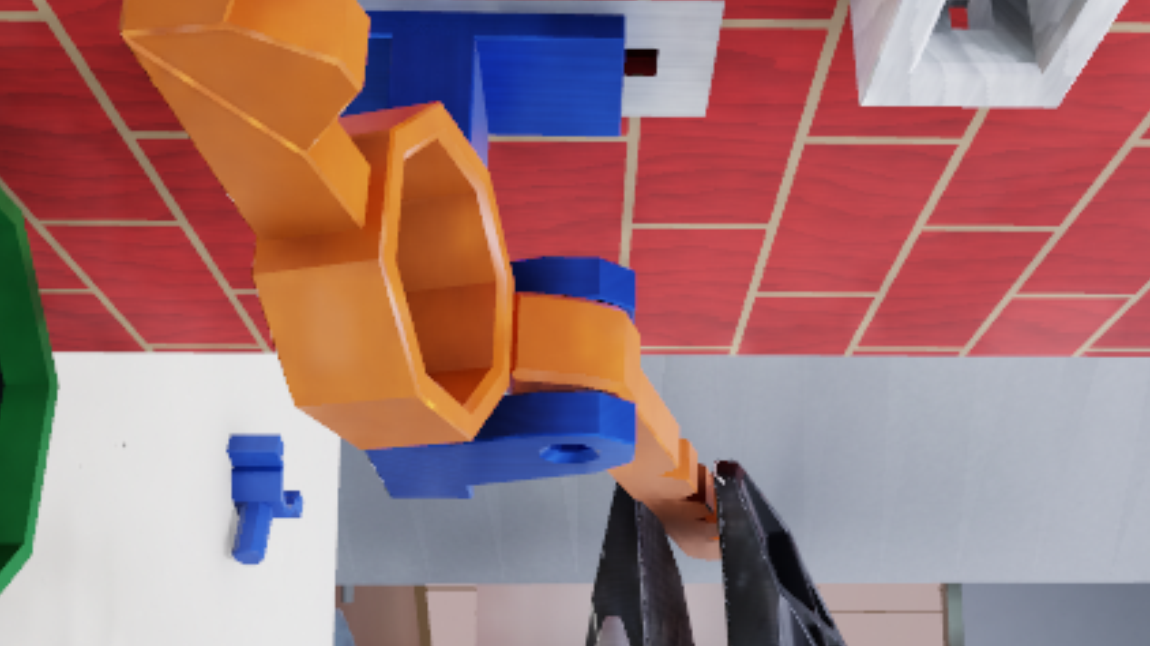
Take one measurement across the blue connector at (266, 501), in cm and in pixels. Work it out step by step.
Actual span ≈ 4.3 cm
Edges: (263, 433), (268, 539)
Span in pixels = √((268 - 263)² + (539 - 433)²) = 106 px
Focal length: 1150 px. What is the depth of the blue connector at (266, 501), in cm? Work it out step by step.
Distance = focal length · actual span / span in pixels = 1150 · 4.3 / 106 = 46.7 cm
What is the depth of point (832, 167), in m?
0.172
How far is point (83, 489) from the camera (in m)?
0.331
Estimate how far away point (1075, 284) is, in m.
0.210
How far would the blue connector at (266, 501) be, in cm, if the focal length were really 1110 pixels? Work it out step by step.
Distance = focal length · actual span / span in pixels = 1110 · 4.3 / 106 = 45.0 cm
